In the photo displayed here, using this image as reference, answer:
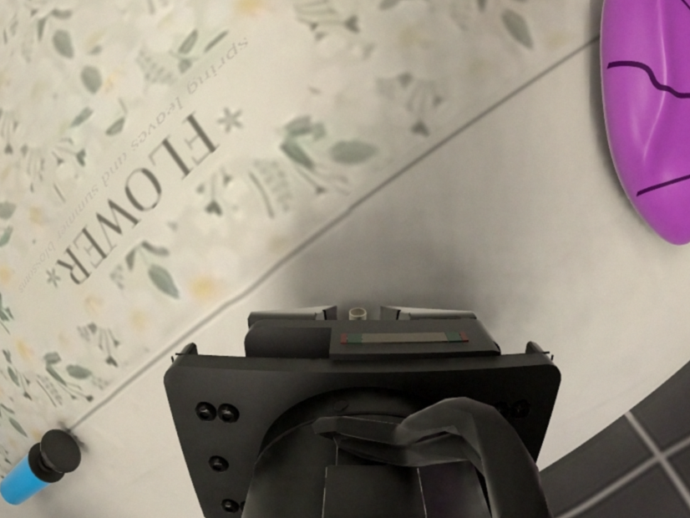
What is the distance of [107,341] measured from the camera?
0.699 ft

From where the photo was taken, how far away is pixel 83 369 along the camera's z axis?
0.221m

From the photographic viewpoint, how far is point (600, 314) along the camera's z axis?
0.205m

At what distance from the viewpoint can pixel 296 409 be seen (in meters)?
0.092

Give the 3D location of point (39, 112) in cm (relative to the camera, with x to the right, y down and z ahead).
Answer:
(-16.7, -8.0, 17.1)

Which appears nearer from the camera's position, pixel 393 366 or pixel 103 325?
pixel 393 366

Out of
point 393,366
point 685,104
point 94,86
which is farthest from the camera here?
point 94,86

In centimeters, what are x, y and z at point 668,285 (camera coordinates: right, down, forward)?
(20.0, 1.6, 19.9)

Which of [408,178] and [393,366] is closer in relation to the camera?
[393,366]

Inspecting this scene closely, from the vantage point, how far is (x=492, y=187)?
0.603 feet

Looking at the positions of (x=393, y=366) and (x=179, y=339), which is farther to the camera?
(x=179, y=339)

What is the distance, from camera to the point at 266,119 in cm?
17.6

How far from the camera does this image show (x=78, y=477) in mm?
257

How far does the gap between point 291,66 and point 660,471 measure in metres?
0.308

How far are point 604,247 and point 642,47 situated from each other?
108 mm

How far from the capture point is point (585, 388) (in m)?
0.221

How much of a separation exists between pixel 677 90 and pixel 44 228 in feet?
1.087

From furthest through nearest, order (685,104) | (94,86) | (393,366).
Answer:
(94,86), (685,104), (393,366)

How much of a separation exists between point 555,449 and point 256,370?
0.244 metres

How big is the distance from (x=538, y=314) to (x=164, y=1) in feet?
0.820

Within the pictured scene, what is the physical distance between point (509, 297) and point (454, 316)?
0.099 meters

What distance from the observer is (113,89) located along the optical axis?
170 mm

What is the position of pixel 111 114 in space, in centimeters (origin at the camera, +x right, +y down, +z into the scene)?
(-11.7, -7.2, 17.3)
